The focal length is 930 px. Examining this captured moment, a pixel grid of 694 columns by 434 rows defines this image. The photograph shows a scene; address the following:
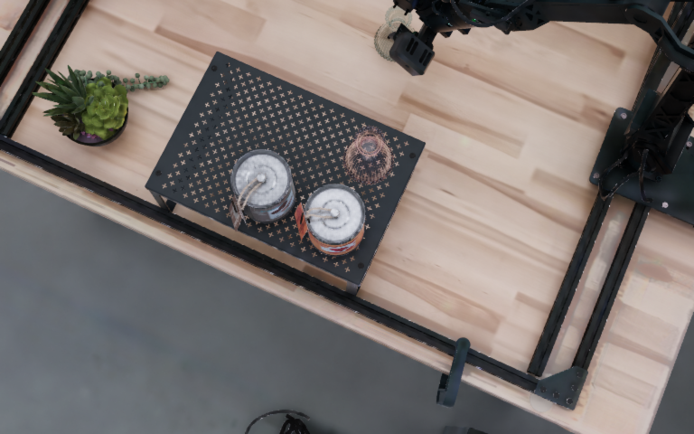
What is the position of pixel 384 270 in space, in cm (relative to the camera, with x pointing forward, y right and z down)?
(137.3, 5.5, 7.9)

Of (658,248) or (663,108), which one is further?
(658,248)

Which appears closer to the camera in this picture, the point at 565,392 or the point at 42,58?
the point at 565,392

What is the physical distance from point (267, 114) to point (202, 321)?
0.994m

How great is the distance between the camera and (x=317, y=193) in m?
1.171

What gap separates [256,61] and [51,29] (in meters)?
0.329

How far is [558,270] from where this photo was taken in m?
1.371

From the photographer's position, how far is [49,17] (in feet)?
4.817

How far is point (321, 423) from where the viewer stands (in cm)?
212.1

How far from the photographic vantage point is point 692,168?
1.378 m

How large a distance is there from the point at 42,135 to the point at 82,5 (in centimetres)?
21.7

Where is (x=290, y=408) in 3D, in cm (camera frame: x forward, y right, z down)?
(212.9, -12.9, 43.7)

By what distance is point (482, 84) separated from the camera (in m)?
1.438

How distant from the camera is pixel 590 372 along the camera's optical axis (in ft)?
4.387

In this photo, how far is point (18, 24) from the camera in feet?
4.738

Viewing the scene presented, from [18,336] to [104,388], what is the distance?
238 mm

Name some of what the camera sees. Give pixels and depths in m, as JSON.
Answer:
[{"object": "metal can", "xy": [351, 241], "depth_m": 1.176}, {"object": "pink glass candlestick holder", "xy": [366, 161], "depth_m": 1.216}, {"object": "green potted succulent plant", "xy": [87, 119], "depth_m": 1.355}, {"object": "black metal rack", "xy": [390, 192], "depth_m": 1.257}]

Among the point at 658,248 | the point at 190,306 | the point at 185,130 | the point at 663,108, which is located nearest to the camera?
the point at 663,108
